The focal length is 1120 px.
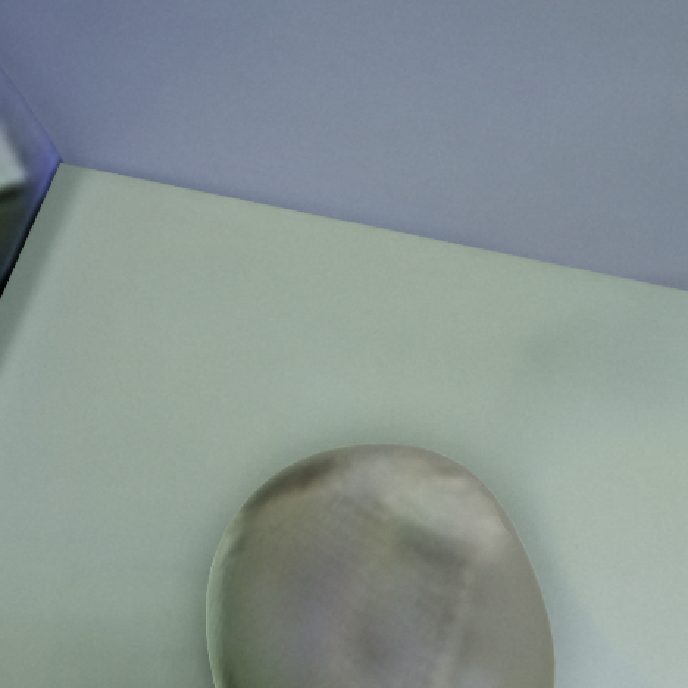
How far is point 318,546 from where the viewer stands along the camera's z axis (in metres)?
0.160

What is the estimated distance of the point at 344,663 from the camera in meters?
0.152

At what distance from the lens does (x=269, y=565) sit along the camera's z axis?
0.161 meters

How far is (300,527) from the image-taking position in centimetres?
16.2

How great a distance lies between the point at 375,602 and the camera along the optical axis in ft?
0.505

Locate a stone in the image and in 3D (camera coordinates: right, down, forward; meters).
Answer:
(416, 650), at (0.010, 0.041, 0.149)

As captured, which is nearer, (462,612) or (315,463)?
(462,612)

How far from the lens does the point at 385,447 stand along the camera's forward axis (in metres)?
0.170

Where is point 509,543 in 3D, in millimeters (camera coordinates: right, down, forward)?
(23, 28, 158)

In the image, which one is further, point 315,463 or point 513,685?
point 315,463

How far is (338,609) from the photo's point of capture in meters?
0.155

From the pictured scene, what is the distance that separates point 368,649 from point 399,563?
0.040ft

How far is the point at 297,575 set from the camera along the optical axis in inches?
6.25

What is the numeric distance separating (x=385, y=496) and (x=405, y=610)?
17 millimetres

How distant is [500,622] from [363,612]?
1.9cm

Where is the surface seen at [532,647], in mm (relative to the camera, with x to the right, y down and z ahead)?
(25, 41, 149)

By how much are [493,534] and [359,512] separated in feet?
0.063
